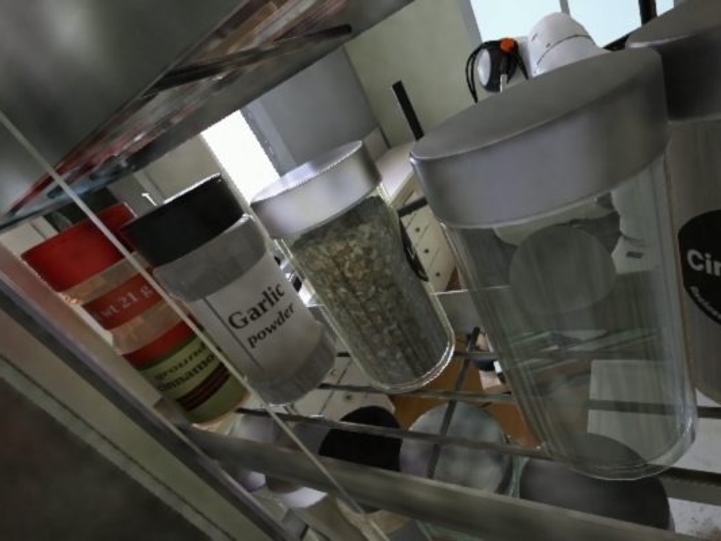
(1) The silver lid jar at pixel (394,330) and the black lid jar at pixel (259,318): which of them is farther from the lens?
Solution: black lid jar
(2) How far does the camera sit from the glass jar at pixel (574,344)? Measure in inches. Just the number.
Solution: 2.7
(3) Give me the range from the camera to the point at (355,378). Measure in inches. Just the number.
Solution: 76.2
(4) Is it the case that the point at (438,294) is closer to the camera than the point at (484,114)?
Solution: No.
